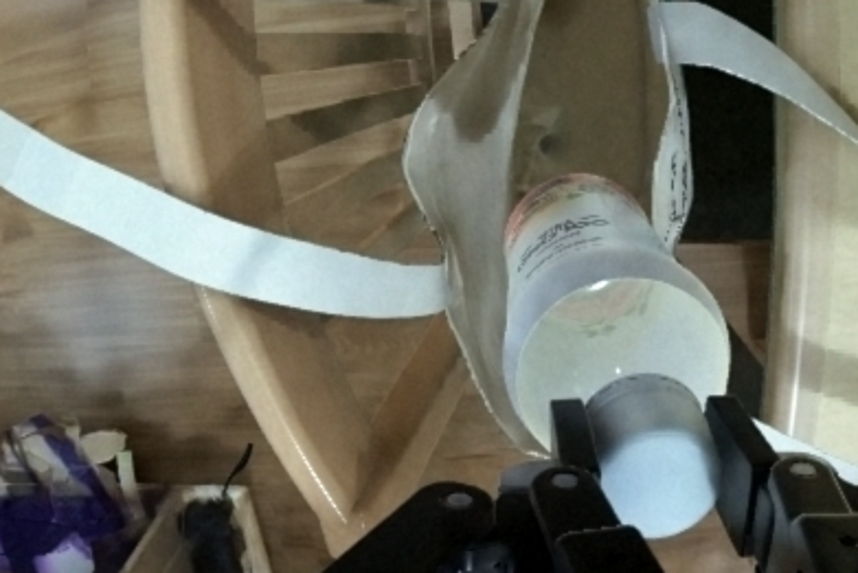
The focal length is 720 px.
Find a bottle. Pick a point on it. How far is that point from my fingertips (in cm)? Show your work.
Where the fingertips would meet: pixel (641, 435), depth ≈ 16.8 cm
Bottle: pixel (595, 297), depth ≈ 18.3 cm
Ahead = object depth - fingertip depth = 18.3 - 16.8 = 1.5 cm
Right of the fingertips ≈ -1.0 cm
Down from the fingertips ≈ -3.3 cm
Distance = sqrt(ahead^2 + right^2 + down^2) = sqrt(1.5^2 + (-1.0)^2 + (-3.3)^2) = 3.8 cm
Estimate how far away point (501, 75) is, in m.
0.428
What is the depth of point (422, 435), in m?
0.431
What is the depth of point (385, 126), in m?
1.120
